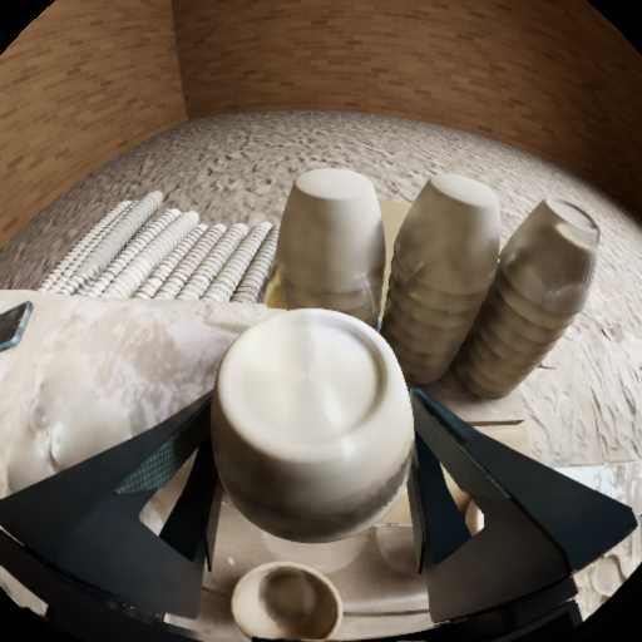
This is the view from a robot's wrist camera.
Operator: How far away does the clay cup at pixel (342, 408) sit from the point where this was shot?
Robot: 2.2 inches
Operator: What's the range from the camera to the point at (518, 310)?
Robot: 5.8 inches
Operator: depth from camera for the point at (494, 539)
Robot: 1.4 inches
